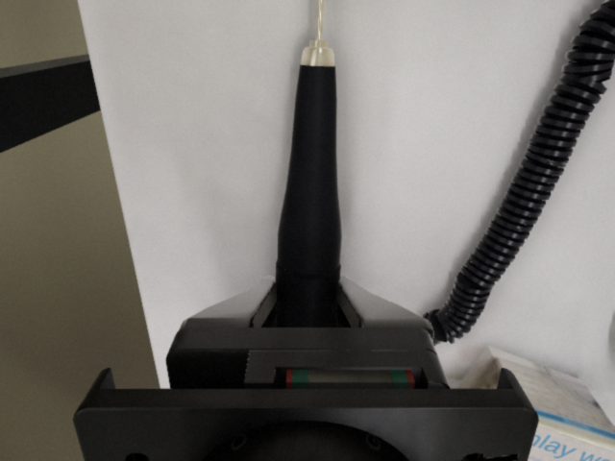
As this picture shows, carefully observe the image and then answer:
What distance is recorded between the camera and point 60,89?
0.366 metres

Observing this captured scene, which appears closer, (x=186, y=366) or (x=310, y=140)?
(x=186, y=366)

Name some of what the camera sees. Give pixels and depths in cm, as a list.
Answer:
- black coiled handpiece cord (507, 242): 18.4 cm
- black rotary handpiece (307, 172): 16.3 cm

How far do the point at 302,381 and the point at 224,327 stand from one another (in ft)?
0.091

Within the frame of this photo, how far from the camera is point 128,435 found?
99 mm

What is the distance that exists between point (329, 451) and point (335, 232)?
9.3 cm

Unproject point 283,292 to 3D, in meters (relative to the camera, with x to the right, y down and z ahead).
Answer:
(-0.009, 0.025, 0.181)

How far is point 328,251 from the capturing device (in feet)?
0.566

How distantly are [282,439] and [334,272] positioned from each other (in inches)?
3.60

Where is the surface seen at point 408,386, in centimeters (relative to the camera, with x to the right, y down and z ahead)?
(2.3, 3.5, 10.3)

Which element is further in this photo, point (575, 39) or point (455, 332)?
point (455, 332)

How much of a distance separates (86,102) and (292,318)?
0.332 m

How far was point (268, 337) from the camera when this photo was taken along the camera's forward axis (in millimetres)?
116

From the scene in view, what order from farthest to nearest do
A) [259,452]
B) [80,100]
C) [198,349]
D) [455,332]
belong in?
[80,100] → [455,332] → [198,349] → [259,452]

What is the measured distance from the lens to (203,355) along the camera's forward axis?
0.369 feet

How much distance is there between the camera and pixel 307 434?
3.70 inches

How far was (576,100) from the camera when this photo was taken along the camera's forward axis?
16.0cm

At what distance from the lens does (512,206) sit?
0.590 feet
